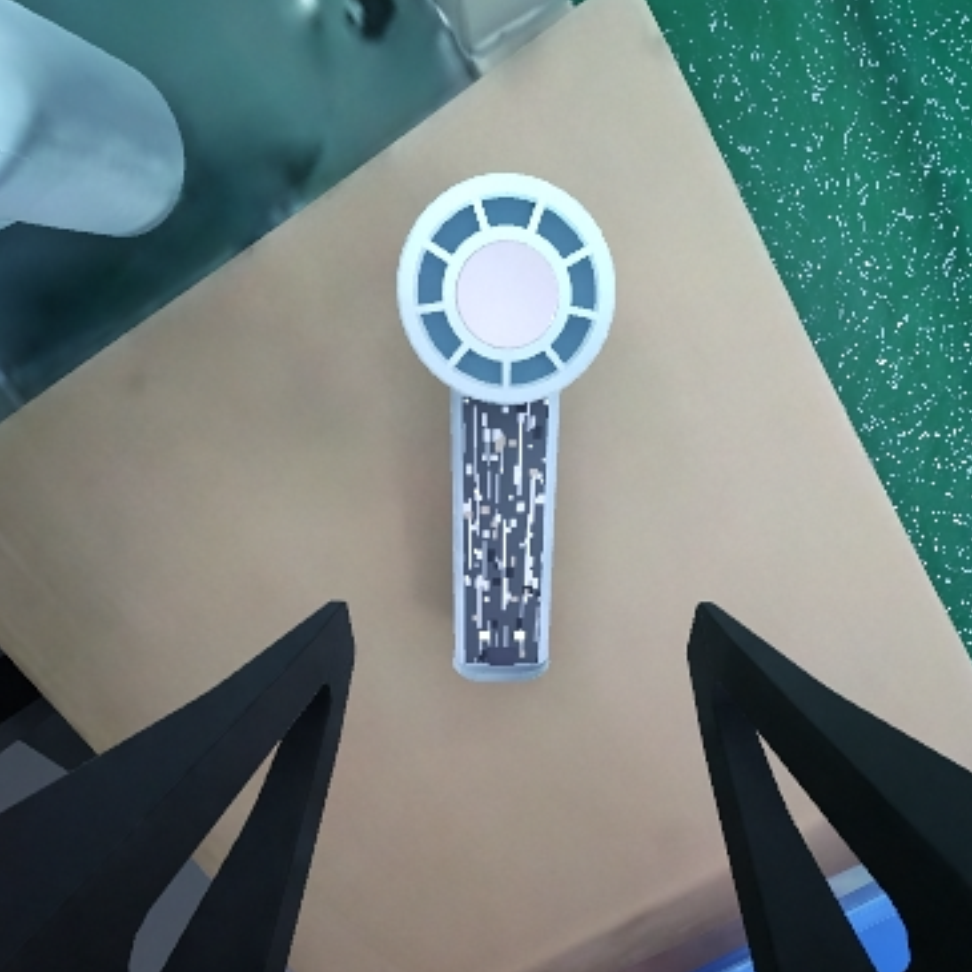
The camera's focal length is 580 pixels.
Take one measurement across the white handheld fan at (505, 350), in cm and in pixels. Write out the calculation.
Physical size ≈ 14.1 cm
Edge pixels: (505, 173), (505, 665)
Size in the image = 665 − 173 = 492 px
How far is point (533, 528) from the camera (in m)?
0.175
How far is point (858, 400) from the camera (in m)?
0.233
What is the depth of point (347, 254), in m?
0.195
